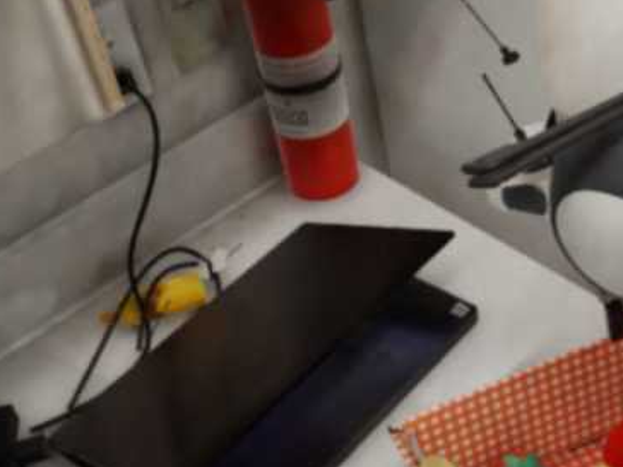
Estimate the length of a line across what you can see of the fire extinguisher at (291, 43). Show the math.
Physical size ≈ 8.4 cm
Edges: (255, 51), (335, 34)
Size in pixels = sqrt((335 - 255)^2 + (51 - 34)^2) = 82 px
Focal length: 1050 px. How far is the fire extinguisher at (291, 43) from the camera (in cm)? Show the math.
Depth = focal length * physical size / size in pixels = 1050 * 8.4 / 82 = 107.6 cm
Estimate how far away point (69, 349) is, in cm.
107.3
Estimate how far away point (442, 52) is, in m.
1.128
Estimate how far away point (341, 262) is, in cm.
100.9
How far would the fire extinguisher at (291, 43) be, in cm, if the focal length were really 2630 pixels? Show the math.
Depth = focal length * physical size / size in pixels = 2630 * 8.4 / 82 = 269.4 cm
